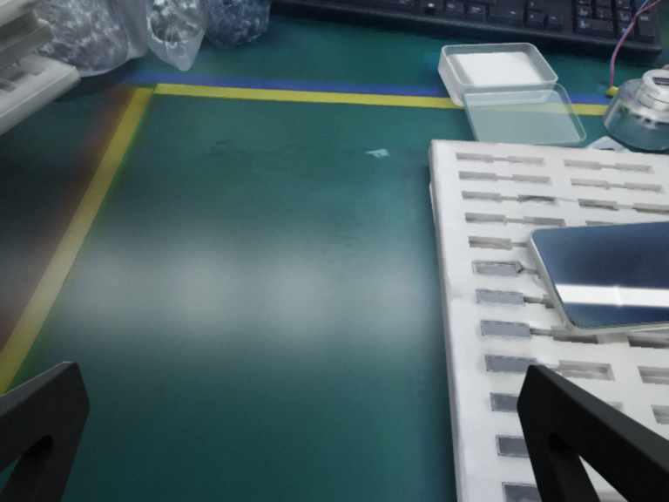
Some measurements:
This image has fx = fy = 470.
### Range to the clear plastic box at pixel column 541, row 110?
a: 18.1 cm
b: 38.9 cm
b

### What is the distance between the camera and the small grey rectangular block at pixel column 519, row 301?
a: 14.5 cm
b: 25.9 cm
b

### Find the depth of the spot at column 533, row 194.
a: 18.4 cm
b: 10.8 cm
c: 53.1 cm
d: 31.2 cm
d

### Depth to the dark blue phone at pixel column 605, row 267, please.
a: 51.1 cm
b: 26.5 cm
b

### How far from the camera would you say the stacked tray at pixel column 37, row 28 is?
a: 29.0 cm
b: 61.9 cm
a

